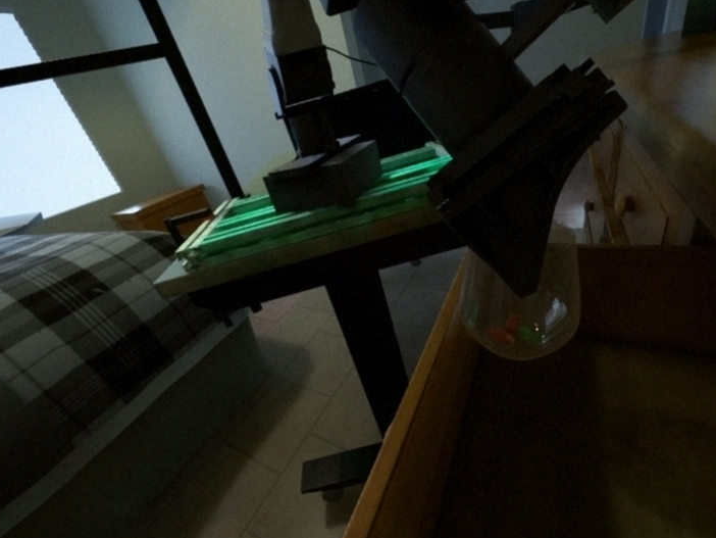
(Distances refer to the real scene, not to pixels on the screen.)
Euclidean distance the point at 684,520 to the point at 304,167 = 18.6 in
which farther the point at 304,167 or the point at 684,520 = the point at 304,167
the point at 631,139 distance from lens = 21.5 in
